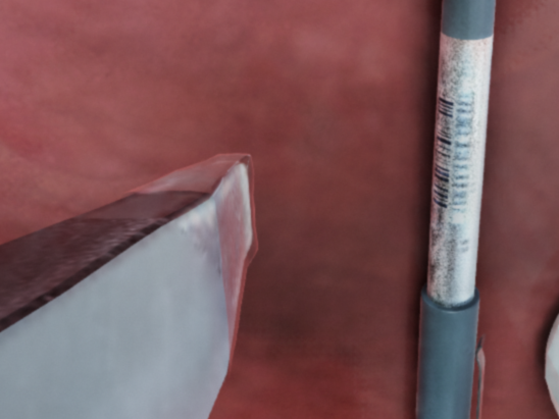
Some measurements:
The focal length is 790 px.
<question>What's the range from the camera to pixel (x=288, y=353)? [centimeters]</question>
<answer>17.2</answer>
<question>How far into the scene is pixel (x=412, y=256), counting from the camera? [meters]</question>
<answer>0.161</answer>
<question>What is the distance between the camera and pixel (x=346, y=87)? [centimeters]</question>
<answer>14.0</answer>
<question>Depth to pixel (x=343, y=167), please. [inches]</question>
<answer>5.9</answer>
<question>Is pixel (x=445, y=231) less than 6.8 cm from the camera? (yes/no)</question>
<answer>no</answer>
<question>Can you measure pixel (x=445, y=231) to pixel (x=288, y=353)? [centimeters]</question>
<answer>4.5</answer>
